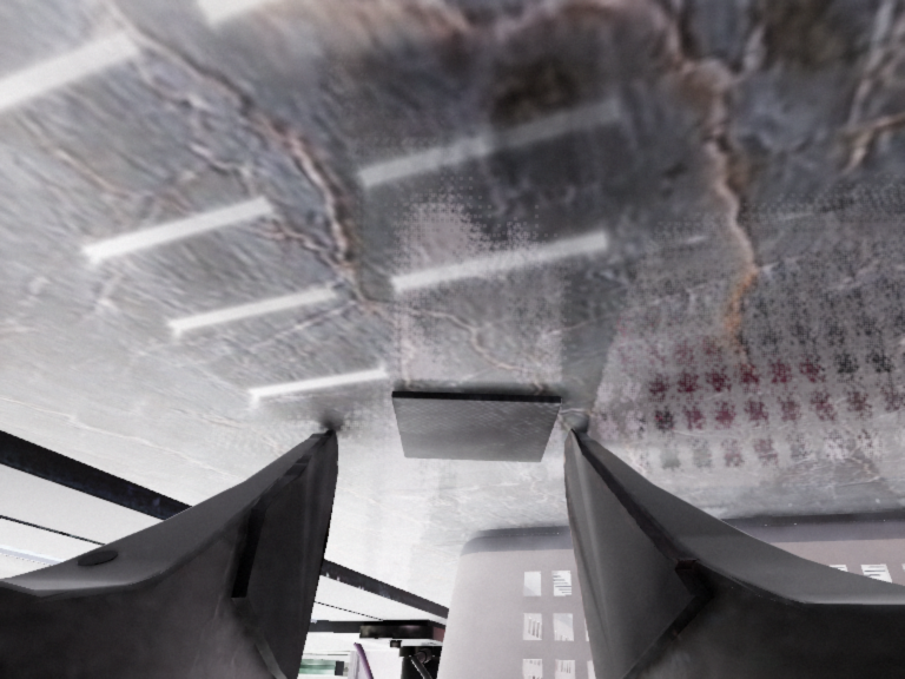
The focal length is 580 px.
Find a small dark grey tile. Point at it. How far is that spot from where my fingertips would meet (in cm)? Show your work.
Where the fingertips would meet: at (448, 427), depth ~ 14.1 cm
Small dark grey tile: at (448, 420), depth ~ 13.3 cm
Forward = object depth - fingertip depth = 13.3 - 14.1 = -0.8 cm
Right of the fingertips ~ 0.0 cm
Down from the fingertips ~ -0.3 cm
Distance = sqrt(forward**2 + right**2 + down**2) = sqrt((-0.8)**2 + 0.0**2 + (-0.3)**2) = 0.9 cm
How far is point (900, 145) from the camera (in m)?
0.067
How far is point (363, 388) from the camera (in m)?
0.126
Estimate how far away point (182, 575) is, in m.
0.071
